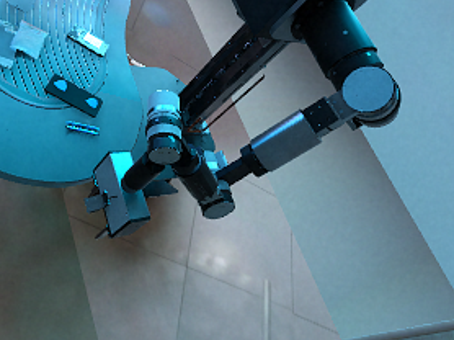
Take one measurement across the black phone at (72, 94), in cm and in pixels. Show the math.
True size ≈ 13.9 cm
Opposite edges: (49, 81), (99, 109)
Apparent size = √((99 - 49)² + (109 - 81)²) = 57 px
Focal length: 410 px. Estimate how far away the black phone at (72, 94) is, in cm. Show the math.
Depth = focal length × true size / apparent size = 410 × 13.9 / 57 = 100.0 cm
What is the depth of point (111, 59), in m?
1.179
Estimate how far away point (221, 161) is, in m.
0.976
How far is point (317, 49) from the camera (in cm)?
92.0
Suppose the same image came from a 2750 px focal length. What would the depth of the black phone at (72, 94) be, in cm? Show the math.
Depth = focal length × true size / apparent size = 2750 × 13.9 / 57 = 670.6 cm
